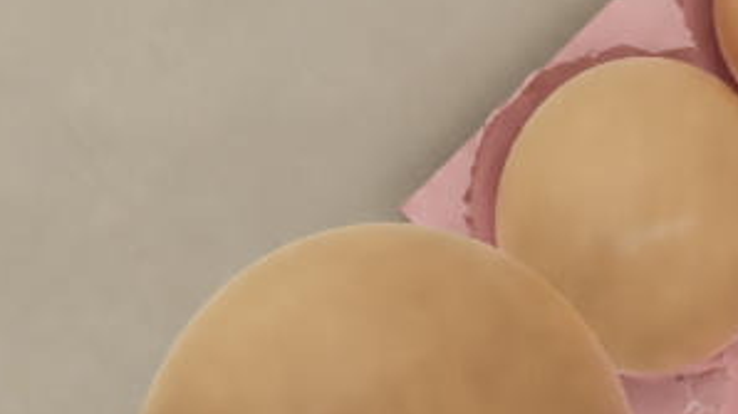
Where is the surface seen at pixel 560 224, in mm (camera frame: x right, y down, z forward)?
(24, 2, 134)

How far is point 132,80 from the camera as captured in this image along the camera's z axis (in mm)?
193

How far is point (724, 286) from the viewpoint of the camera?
0.131 metres

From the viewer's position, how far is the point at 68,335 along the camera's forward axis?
180 mm

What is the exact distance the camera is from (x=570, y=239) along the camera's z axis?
0.437 ft

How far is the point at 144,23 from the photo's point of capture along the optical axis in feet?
0.645

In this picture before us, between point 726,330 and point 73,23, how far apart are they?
12.5 centimetres

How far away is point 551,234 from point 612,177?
0.010 meters

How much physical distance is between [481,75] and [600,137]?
60 millimetres

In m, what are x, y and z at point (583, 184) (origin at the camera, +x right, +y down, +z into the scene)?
(0.026, -0.003, 0.134)

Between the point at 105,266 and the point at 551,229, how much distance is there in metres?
0.082

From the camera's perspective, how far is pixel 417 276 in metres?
0.071

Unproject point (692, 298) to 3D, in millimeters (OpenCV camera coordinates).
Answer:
(39, 11, 130)

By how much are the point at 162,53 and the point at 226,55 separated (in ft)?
0.037

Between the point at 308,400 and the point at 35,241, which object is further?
the point at 35,241

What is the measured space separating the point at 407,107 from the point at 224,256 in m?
0.041

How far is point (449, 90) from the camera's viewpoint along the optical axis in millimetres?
192

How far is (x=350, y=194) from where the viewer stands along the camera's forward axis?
0.613 ft

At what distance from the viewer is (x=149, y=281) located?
0.599 ft
